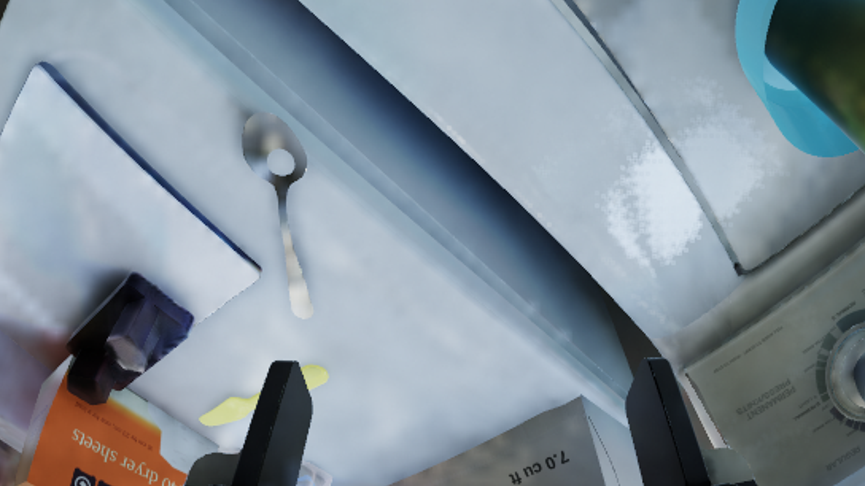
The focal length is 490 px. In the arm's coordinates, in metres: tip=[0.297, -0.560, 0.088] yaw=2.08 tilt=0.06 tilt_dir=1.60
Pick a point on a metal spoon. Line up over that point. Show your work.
Metal spoon: at (259, 140)
Going straight down, the gripper lands at: (448, 124)
Error right in the picture ≈ -0.099 m
Error up in the picture ≈ 0.001 m
Picture right, in the arm's axes = (cos(yaw), sin(yaw)) = (cos(2.08), sin(2.08)) = (-0.487, 0.873)
Picture up, in the arm's axes = (-sin(yaw), cos(yaw)) = (-0.873, -0.487)
Move = error right × picture right + error up × picture up = -0.099 × (-0.487, 0.873) + 0.001 × (-0.873, -0.487) = (0.047, -0.087) m
Goal = tip + move = (0.297, -0.560) + (0.047, -0.087) = (0.344, -0.647) m
Length of the move = √(0.047² + (-0.087)²) = 0.099 m
Lined up to begin with (within 0.02 m)? 0.099 ≥ 0.02, so no
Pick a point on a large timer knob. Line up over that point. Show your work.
Large timer knob: at (862, 375)
Going straight down, the gripper lands at: (448, 124)
Error right in the picture ≈ 0.279 m
Error up in the picture ≈ -0.124 m
Picture right, in the arm's axes = (cos(yaw), sin(yaw)) = (cos(2.08), sin(2.08)) = (-0.487, 0.873)
Picture up, in the arm's axes = (-sin(yaw), cos(yaw)) = (-0.873, -0.487)
Move = error right × picture right + error up × picture up = 0.279 × (-0.487, 0.873) + (-0.124) × (-0.873, -0.487) = (-0.028, 0.304) m
Goal = tip + move = (0.297, -0.560) + (-0.028, 0.304) = (0.269, -0.256) m
Length of the move = √((-0.028)² + 0.304²) = 0.305 m
Lined up to begin with (within 0.02 m)? 0.305 ≥ 0.02, so no
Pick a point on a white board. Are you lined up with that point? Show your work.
White board: at (19, 267)
Going straight down, the gripper lands at: (448, 124)
Error right in the picture ≈ -0.342 m
Error up in the picture ≈ -0.084 m
Picture right, in the arm's axes = (cos(yaw), sin(yaw)) = (cos(2.08), sin(2.08)) = (-0.487, 0.873)
Picture up, in the arm's axes = (-sin(yaw), cos(yaw)) = (-0.873, -0.487)
Move = error right × picture right + error up × picture up = -0.342 × (-0.487, 0.873) + (-0.084) × (-0.873, -0.487) = (0.240, -0.258) m
Goal = tip + move = (0.297, -0.560) + (0.240, -0.258) = (0.537, -0.818) m
Length of the move = √(0.240² + (-0.258)²) = 0.352 m
Lined up (within 0.02 m)? 0.352 ≥ 0.02, so no
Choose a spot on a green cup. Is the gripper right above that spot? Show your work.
Green cup: at (861, 38)
Going straight down, the gripper lands at: (448, 124)
Error right in the picture ≈ 0.158 m
Error up in the picture ≈ 0.084 m
Picture right, in the arm's axes = (cos(yaw), sin(yaw)) = (cos(2.08), sin(2.08)) = (-0.487, 0.873)
Picture up, in the arm's axes = (-sin(yaw), cos(yaw)) = (-0.873, -0.487)
Move = error right × picture right + error up × picture up = 0.158 × (-0.487, 0.873) + 0.084 × (-0.873, -0.487) = (-0.150, 0.097) m
Goal = tip + move = (0.297, -0.560) + (-0.150, 0.097) = (0.147, -0.463) m
Length of the move = √((-0.150)² + 0.097²) = 0.179 m
Lined up (within 0.02 m)? 0.179 ≥ 0.02, so no
